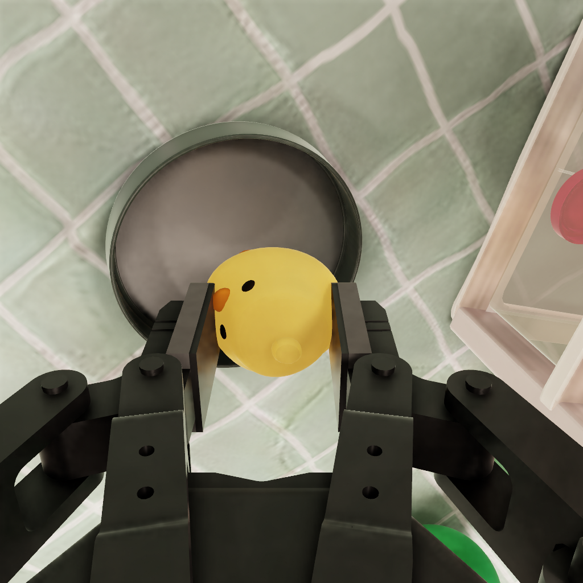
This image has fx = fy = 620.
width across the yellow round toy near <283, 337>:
31mm
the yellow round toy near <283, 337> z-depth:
152mm
